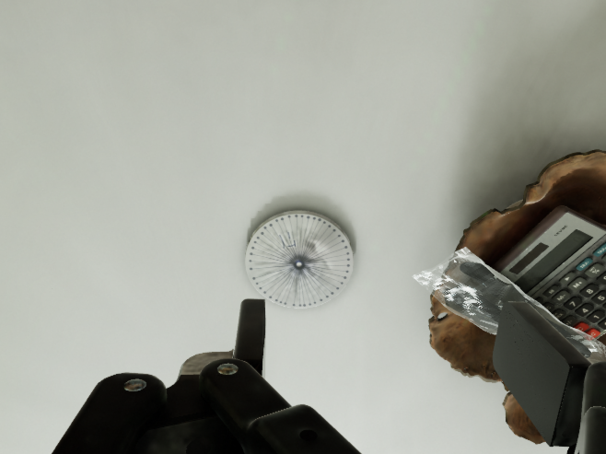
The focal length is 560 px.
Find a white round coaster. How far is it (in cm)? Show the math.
Position in the image: (273, 254)
Opposite edges: (245, 259), (353, 259)
Size in pixels = 353 - 245 = 108 px
Actual size ≈ 10.2 cm
Depth = focal length × actual size / size in pixels = 560 × 10.2 / 108 = 52.9 cm
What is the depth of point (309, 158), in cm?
48.5
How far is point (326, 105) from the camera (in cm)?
46.2
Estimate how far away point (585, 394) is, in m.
0.11
